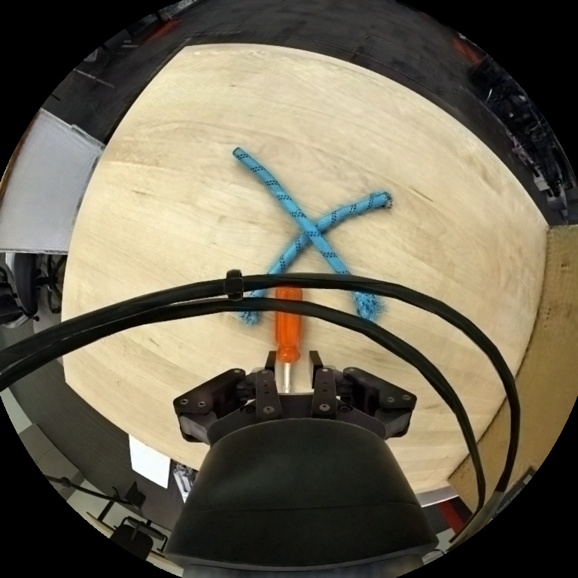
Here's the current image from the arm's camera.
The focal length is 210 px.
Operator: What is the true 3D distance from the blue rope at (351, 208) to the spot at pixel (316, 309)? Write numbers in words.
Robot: twenty centimetres
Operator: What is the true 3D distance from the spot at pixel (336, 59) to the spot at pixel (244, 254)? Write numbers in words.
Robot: forty centimetres
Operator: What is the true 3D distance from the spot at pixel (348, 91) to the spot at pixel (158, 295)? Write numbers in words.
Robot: thirty-eight centimetres
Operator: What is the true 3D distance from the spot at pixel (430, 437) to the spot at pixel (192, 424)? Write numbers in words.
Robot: forty-four centimetres
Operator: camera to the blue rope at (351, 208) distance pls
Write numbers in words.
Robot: twenty-three centimetres
